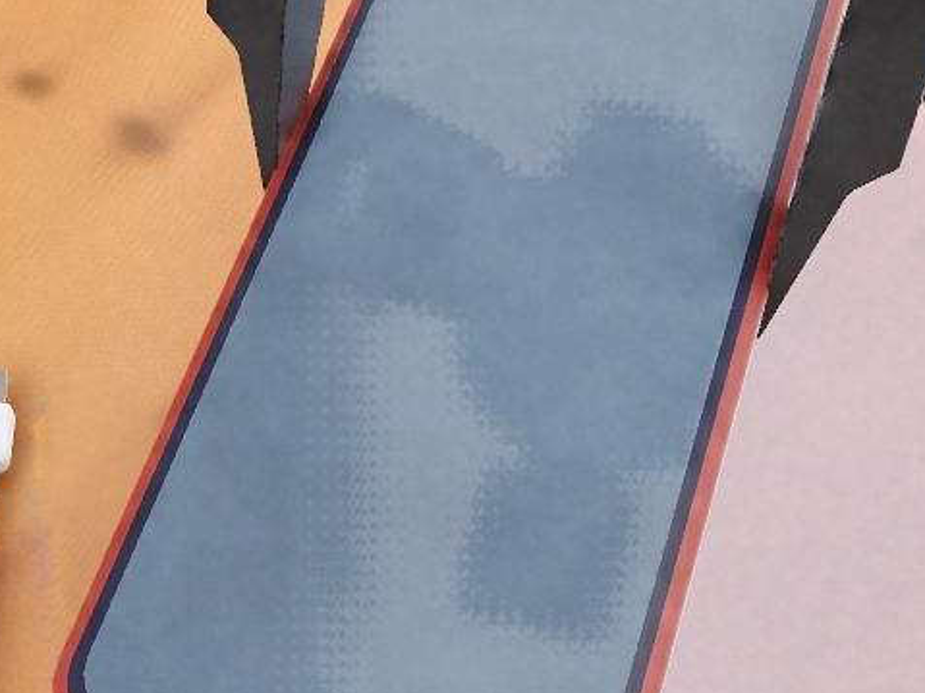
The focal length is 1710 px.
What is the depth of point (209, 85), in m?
0.382
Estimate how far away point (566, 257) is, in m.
0.254
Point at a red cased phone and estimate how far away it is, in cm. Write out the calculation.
Position in the image: (364, 514)
Endpoints: (214, 305), (727, 441)
Apparent size = √((727 - 214)² + (441 - 305)²) = 531 px
Physical size ≈ 7.7 cm
Depth = focal length × physical size / apparent size = 1710 × 7.7 / 531 = 24.8 cm
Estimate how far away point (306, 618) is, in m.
0.228
